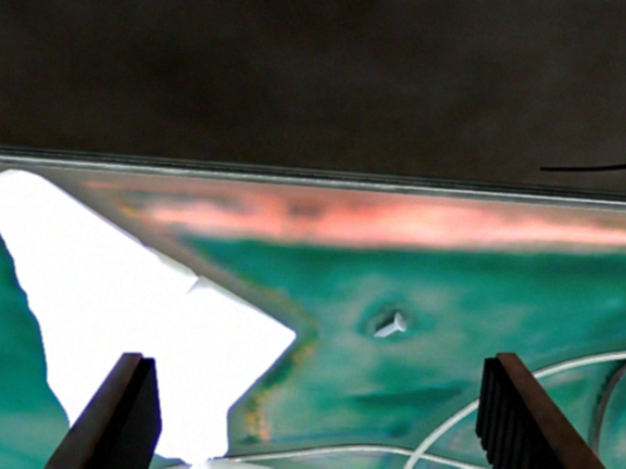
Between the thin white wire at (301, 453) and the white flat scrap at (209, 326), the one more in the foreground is the white flat scrap.
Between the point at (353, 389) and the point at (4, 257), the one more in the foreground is the point at (4, 257).
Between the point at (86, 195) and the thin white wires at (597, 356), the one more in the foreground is the point at (86, 195).
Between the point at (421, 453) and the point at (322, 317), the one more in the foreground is the point at (322, 317).
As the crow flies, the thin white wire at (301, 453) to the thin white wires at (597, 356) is 0.115 m.
